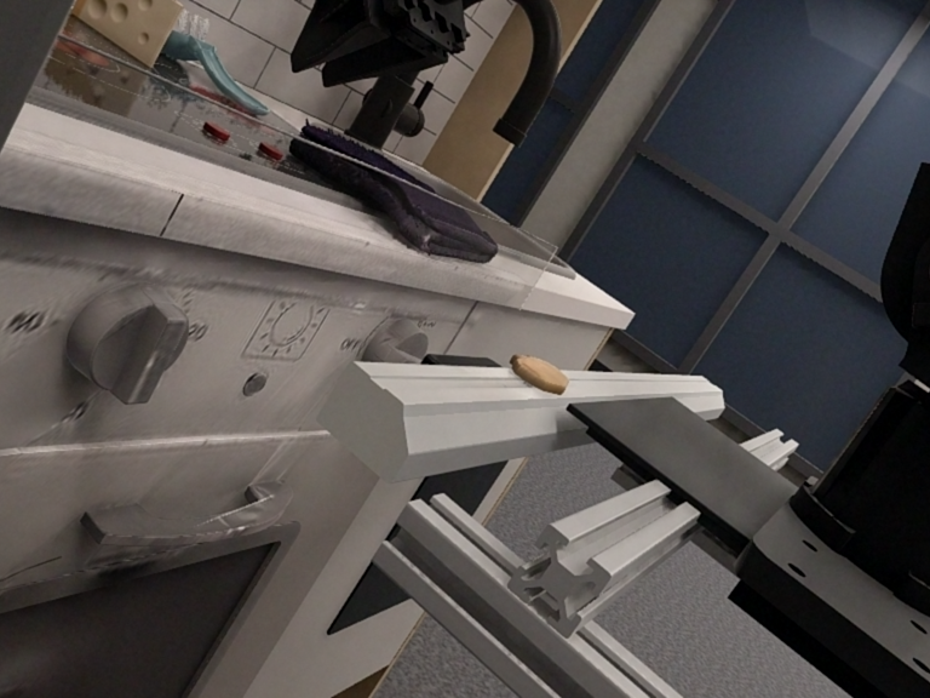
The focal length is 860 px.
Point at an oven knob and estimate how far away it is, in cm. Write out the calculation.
Position in the image: (119, 320)
Opposite edges: (95, 384), (160, 288)
Size in pixels = sqrt((160 - 95)^2 + (384 - 288)^2) = 116 px
Physical size: about 4.1 cm
Distance = focal length * physical size / size in pixels = 860 * 4.1 / 116 = 30.4 cm
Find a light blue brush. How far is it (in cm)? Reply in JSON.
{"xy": [177, 47], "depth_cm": 51.2}
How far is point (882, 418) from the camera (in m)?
0.307
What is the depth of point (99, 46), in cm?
42.0
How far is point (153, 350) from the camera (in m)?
0.305
